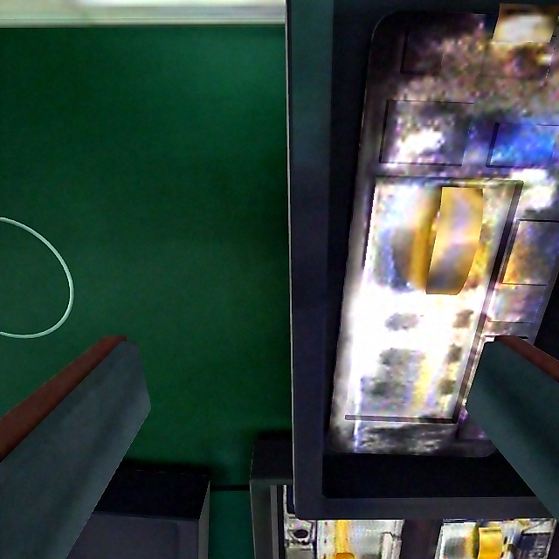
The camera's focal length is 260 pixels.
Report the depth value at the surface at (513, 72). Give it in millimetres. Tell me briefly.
In this image, the depth of the surface at (513, 72) is roughly 76 mm.
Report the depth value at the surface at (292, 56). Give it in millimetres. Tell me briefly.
In this image, the depth of the surface at (292, 56) is roughly 66 mm.
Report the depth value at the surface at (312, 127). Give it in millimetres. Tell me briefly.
In this image, the depth of the surface at (312, 127) is roughly 71 mm.
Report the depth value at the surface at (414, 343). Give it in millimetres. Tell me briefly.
In this image, the depth of the surface at (414, 343) is roughly 104 mm.
